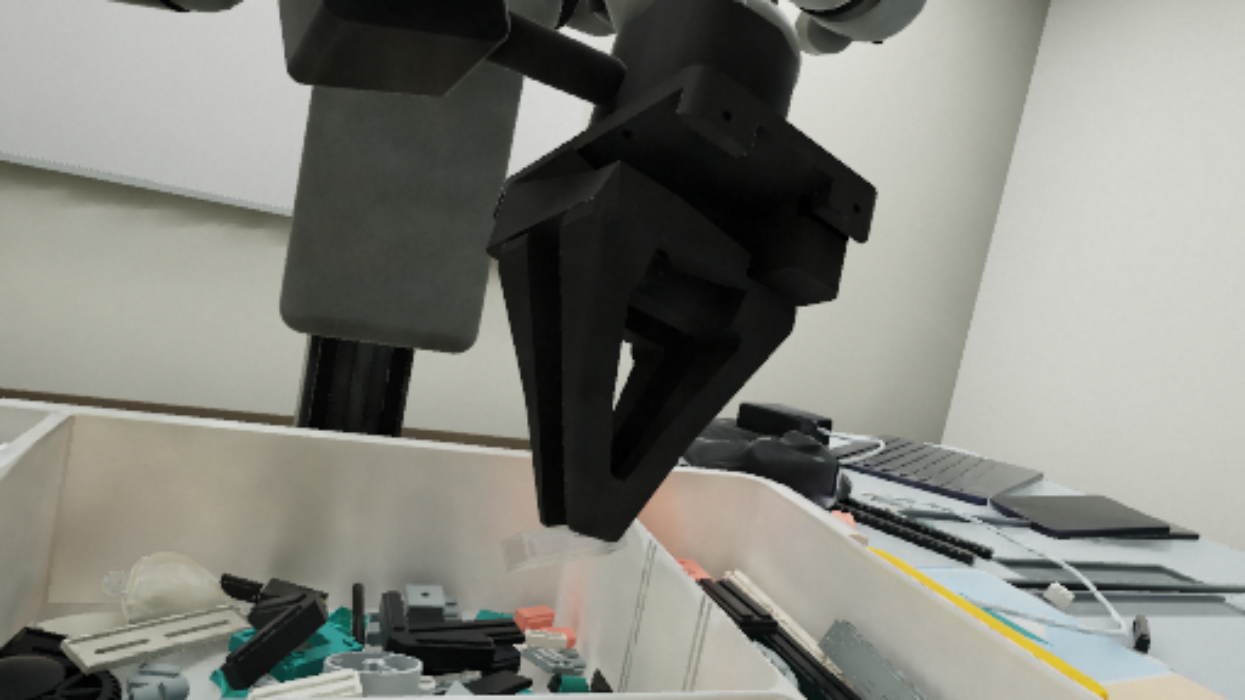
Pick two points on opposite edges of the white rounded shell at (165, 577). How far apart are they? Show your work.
True size ≈ 2.5 cm
Edge pixels: (161, 552), (173, 614)
Size in the image = √((173 - 161)² + (614 - 552)²) = 63 px
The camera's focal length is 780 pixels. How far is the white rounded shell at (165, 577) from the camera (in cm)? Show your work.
Distance = focal length × true size / size in the image = 780 × 2.5 / 63 = 31.0 cm
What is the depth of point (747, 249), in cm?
21.0
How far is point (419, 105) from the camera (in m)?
0.648
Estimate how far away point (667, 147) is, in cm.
19.6
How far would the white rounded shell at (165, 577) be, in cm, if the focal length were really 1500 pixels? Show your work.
Distance = focal length × true size / size in the image = 1500 × 2.5 / 63 = 59.5 cm
